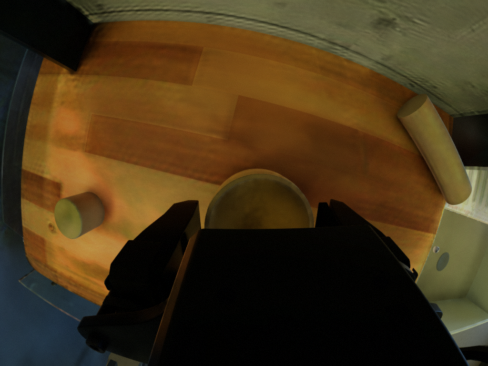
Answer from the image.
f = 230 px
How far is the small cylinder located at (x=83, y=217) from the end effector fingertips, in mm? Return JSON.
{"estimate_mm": 113}
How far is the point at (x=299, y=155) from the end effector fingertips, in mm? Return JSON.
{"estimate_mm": 62}
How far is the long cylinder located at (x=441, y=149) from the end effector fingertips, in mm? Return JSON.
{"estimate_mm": 139}
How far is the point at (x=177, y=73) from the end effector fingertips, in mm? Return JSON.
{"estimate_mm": 109}
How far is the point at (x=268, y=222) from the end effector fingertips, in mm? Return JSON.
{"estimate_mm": 15}
